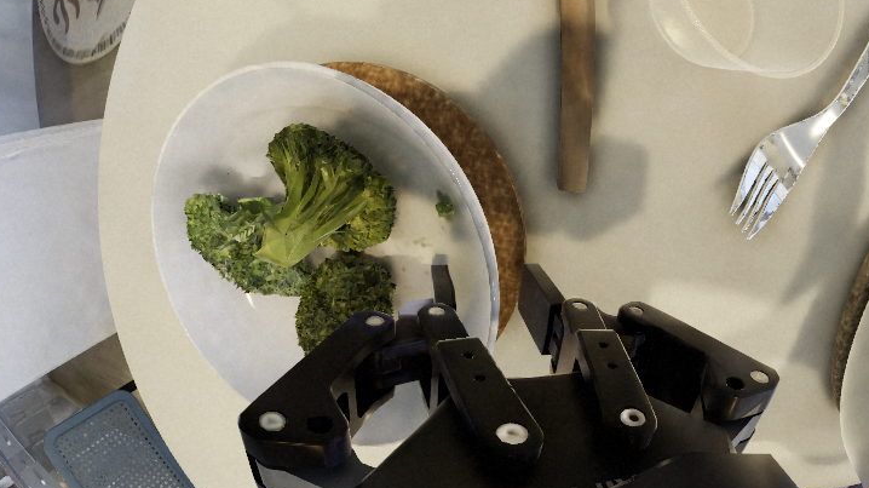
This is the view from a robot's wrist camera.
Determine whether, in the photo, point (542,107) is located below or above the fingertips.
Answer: Point (542,107) appears above the fingertips in the photo.
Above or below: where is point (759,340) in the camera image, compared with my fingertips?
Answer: Point (759,340) appears below the fingertips in the camera image.
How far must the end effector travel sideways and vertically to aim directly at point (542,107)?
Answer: Centering the claw on point (542,107) means moving it 1.1 in right and 2.9 in up.
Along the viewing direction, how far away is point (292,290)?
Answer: The picture puts point (292,290) at a depth of 7.9 in.
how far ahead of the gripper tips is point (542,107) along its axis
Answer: Looking down the gripper's axis, the fingertips are behind point (542,107) by 1.0 in.
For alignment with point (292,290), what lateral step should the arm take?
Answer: The lateral offset of point (292,290) from the gripper fingertips is 3.5 in left.
